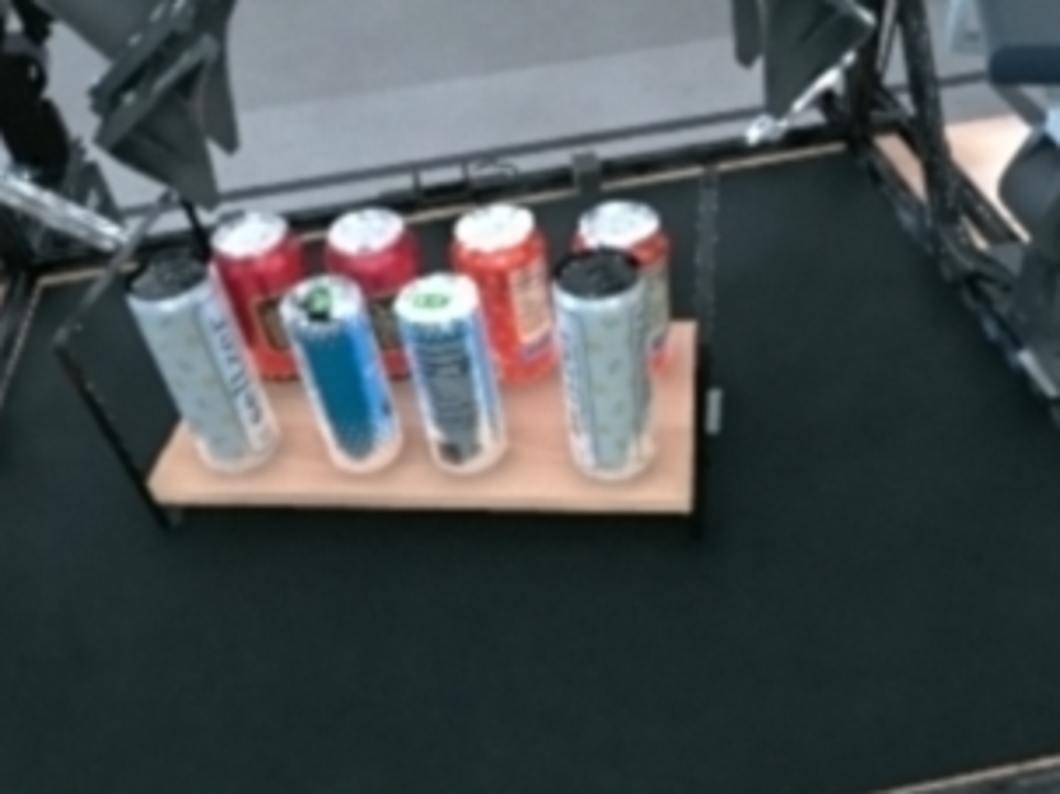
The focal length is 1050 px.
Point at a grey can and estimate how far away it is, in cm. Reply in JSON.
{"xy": [239, 438], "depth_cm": 73.9}
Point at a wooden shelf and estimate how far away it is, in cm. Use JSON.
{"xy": [523, 403], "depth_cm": 78.8}
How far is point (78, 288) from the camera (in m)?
1.039
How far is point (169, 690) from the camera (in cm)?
68.2
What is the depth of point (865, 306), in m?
0.905
